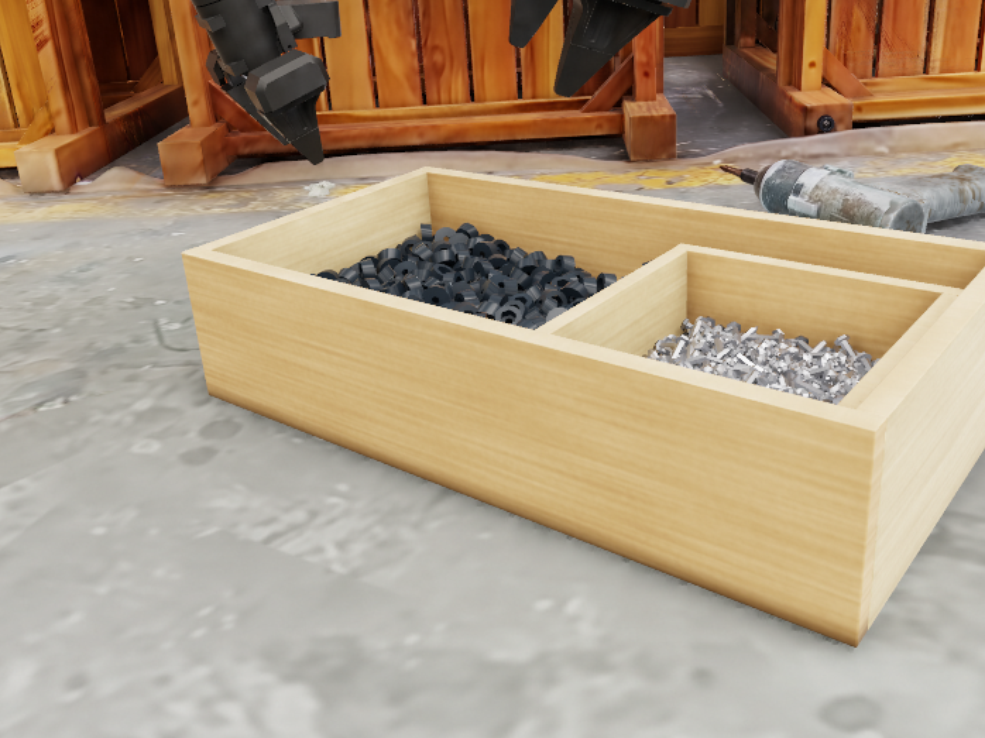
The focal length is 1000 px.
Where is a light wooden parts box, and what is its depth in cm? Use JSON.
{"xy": [807, 521], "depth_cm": 33.7}
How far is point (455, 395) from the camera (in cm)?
42.9
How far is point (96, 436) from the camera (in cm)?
52.8
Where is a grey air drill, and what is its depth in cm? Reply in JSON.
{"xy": [882, 199], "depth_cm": 67.9}
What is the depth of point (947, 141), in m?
0.935
